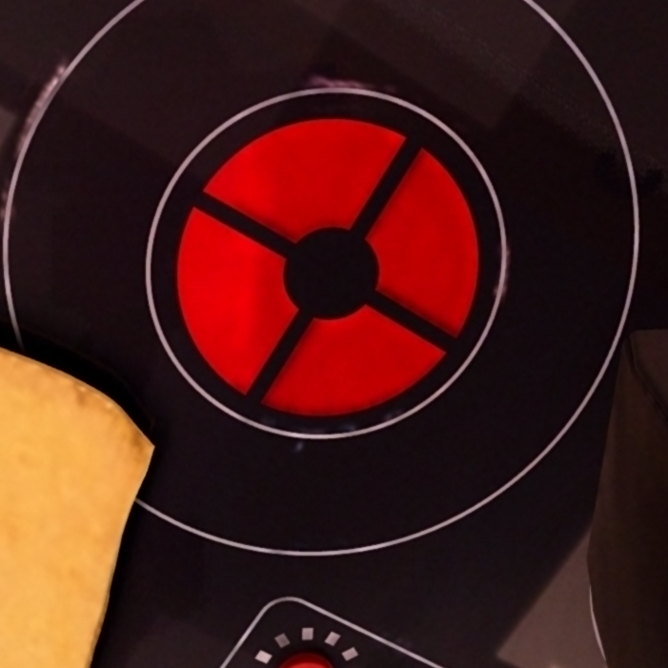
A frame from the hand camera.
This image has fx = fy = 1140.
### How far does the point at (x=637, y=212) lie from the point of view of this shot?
19.8 centimeters

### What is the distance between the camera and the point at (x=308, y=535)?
20.8 centimeters

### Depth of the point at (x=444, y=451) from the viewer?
20.7 centimeters

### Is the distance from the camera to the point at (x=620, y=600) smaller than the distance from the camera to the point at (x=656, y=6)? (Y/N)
Y

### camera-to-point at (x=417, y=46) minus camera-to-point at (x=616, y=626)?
10.1 centimeters

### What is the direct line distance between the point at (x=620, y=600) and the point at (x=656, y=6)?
13.1 centimeters

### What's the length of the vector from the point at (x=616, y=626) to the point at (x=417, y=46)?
12.1 centimeters

